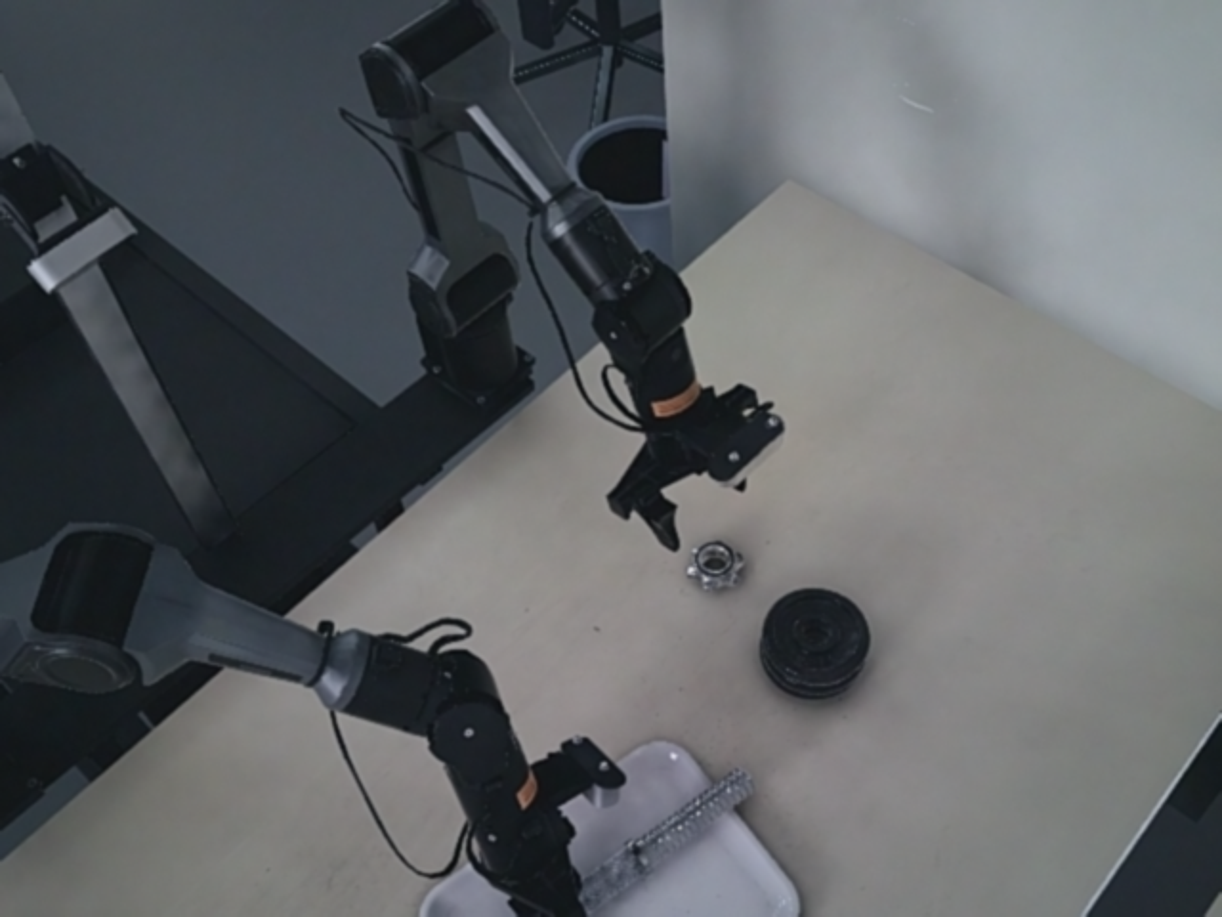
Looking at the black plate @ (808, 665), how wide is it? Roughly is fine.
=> 9 cm.
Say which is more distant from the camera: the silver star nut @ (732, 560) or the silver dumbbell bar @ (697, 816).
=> The silver star nut.
